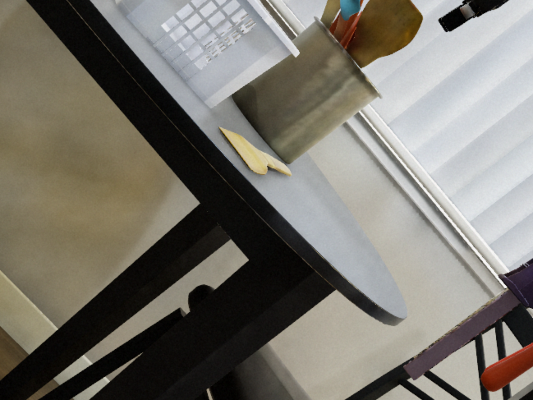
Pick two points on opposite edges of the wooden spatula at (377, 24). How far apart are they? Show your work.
Physical span: about 7.0 cm
Opposite edges: (364, 8), (399, 50)
Span in pixels = sqrt((399 - 364)^2 + (50 - 8)^2) = 55 px
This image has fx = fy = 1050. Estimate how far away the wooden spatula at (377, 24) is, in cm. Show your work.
Distance = focal length * physical span / span in pixels = 1050 * 7.0 / 55 = 133.6 cm
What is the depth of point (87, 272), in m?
2.225
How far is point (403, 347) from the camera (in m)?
2.294
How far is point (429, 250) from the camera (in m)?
2.229
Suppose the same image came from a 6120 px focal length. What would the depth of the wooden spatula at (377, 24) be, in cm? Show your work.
Distance = focal length * physical span / span in pixels = 6120 * 7.0 / 55 = 778.9 cm
